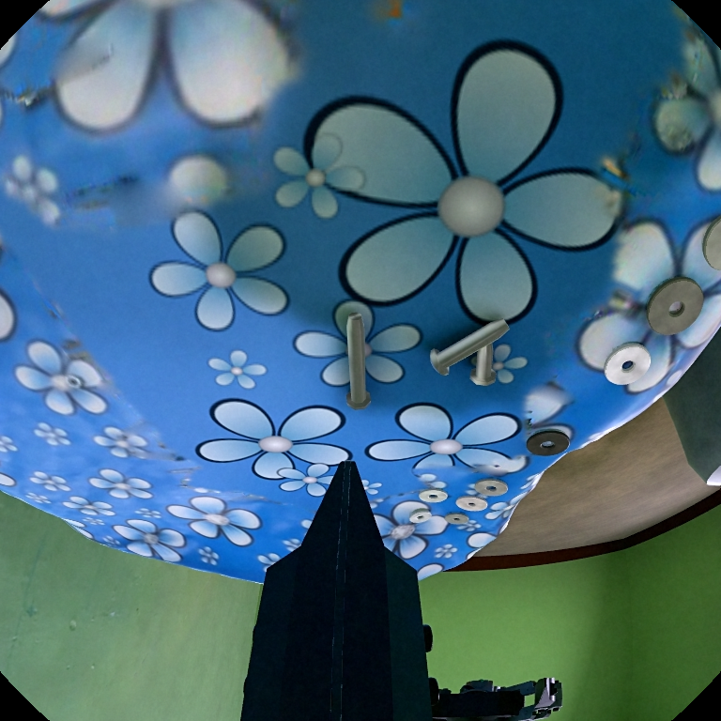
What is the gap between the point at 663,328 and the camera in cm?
6.5

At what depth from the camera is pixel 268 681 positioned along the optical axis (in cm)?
2.7

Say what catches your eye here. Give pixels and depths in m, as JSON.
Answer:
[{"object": "metal fastener", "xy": [354, 331], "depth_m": 0.083}, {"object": "grey washer", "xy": [672, 291], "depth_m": 0.057}, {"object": "silver washer", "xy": [642, 353], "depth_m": 0.073}]

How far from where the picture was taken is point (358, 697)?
25mm

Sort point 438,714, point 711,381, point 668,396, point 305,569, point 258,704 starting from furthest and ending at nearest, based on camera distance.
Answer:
point 668,396 → point 711,381 → point 438,714 → point 305,569 → point 258,704

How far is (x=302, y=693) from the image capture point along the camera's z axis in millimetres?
25

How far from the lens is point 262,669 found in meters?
0.028

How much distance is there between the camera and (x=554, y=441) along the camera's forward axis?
112 millimetres

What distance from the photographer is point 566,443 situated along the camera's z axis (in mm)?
111

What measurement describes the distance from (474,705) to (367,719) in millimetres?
281

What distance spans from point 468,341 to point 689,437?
36.9 cm

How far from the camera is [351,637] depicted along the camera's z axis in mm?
33

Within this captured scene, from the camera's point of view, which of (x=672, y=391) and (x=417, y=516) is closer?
(x=417, y=516)

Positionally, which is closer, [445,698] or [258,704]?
[258,704]

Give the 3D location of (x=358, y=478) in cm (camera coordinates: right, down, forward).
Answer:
(-0.1, 2.6, 6.8)

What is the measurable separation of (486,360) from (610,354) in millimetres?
41

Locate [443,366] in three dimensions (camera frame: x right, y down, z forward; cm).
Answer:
(2.3, 0.2, 8.9)
